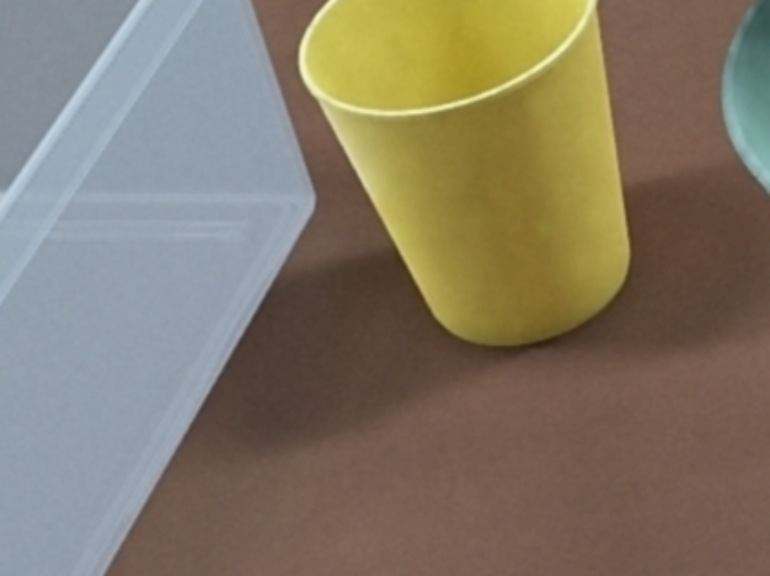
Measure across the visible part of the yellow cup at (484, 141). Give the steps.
Actual size ≈ 6.7 cm
Opposite edges: (349, 158), (612, 126)
Size in pixels = √((612 − 349)² + (158 − 126)²) = 265 px
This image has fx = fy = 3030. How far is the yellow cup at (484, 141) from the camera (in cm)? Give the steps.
Depth = focal length × actual size ÷ size in pixels = 3030 × 6.7 ÷ 265 = 76.6 cm
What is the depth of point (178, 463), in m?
0.792
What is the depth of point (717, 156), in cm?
83.3
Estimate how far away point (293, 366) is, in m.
0.811
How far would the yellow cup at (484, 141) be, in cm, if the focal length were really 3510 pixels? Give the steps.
Depth = focal length × actual size ÷ size in pixels = 3510 × 6.7 ÷ 265 = 88.7 cm
